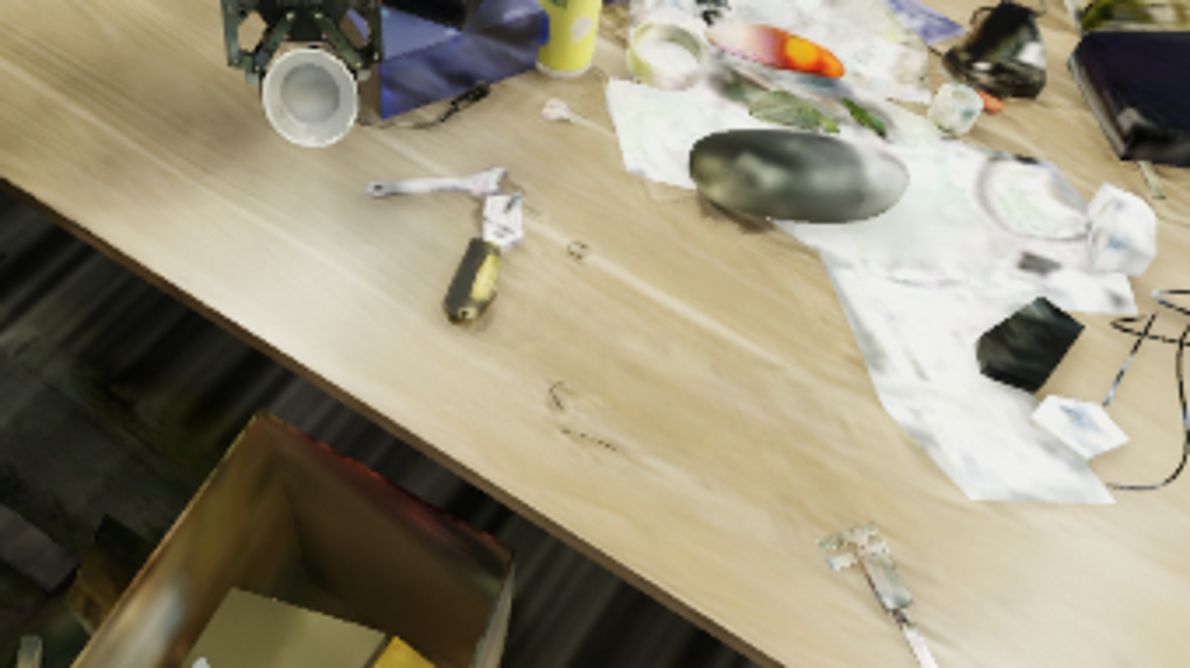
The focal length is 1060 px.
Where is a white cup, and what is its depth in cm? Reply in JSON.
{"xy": [313, 78], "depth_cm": 108.1}
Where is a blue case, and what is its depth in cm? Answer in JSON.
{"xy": [439, 64], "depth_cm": 114.1}
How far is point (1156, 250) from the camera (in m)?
1.197
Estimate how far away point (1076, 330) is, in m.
1.107
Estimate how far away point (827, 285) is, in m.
1.126
